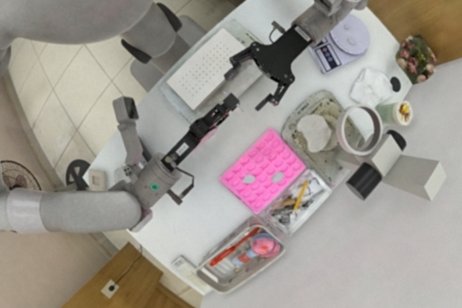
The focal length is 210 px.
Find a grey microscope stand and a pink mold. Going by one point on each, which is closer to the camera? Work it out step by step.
Grey microscope stand: pixel (418, 173), depth: about 22.7 cm
Pink mold: pixel (262, 165), depth: about 56.1 cm
Depths: 22.7 < 56.1
Answer: grey microscope stand
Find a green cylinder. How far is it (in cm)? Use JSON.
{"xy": [400, 116], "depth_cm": 43.7}
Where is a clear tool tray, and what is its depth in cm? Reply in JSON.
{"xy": [310, 191], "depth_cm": 56.2}
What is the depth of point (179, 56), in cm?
83.4
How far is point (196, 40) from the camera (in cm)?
107.0
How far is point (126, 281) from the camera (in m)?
1.030
